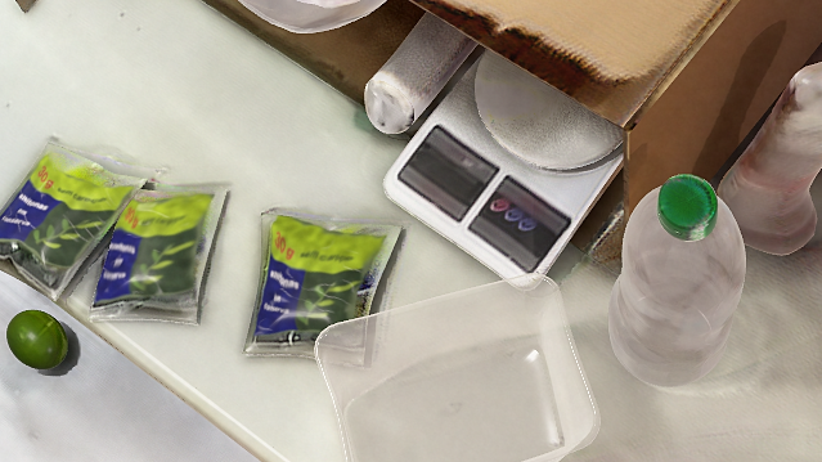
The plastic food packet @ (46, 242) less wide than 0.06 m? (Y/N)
N
